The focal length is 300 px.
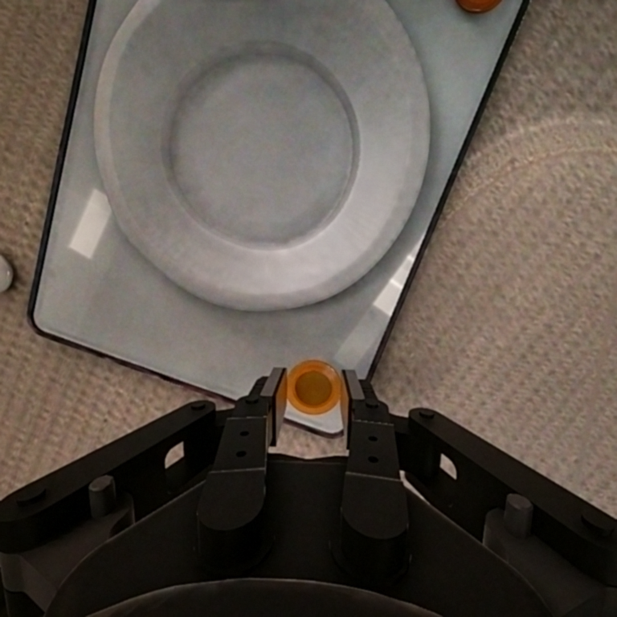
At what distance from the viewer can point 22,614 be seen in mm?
64

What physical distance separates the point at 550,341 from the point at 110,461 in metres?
0.24

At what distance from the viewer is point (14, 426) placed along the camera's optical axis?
22.0cm

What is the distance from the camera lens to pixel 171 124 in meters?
0.18

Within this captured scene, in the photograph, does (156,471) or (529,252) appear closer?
(156,471)

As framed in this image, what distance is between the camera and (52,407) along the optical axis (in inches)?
8.52

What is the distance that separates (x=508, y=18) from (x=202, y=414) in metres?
0.25

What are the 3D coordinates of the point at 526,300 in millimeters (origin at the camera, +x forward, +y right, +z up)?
(189, 137, 5)

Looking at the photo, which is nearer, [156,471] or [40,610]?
[40,610]

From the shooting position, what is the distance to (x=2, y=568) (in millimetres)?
62

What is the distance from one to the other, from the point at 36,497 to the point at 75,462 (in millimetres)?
13

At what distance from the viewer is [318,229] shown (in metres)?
0.18

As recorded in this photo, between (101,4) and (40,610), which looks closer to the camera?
(40,610)

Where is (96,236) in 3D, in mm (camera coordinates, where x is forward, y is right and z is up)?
(191, -134, 45)

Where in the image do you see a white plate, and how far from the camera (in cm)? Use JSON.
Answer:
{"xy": [336, 138], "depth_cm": 17.4}

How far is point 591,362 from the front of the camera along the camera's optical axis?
0.19 metres

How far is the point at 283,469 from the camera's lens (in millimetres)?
78

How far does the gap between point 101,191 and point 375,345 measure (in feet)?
0.64
